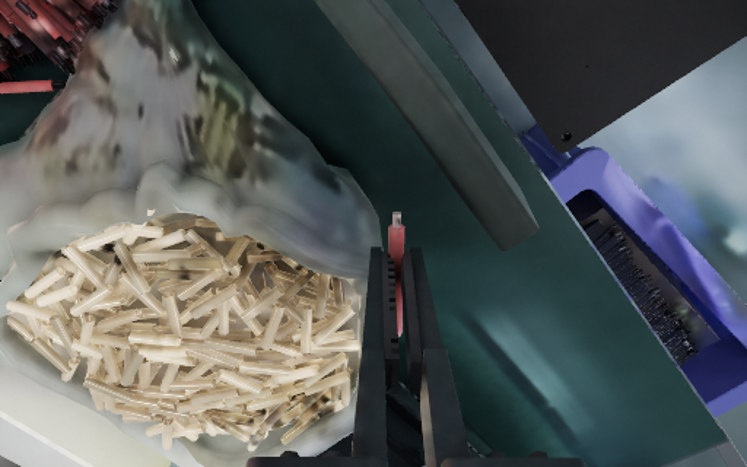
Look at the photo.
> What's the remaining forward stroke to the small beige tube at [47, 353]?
~3 cm
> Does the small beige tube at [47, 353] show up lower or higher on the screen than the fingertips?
lower
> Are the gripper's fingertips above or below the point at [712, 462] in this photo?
above
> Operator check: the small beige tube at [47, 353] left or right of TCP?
left
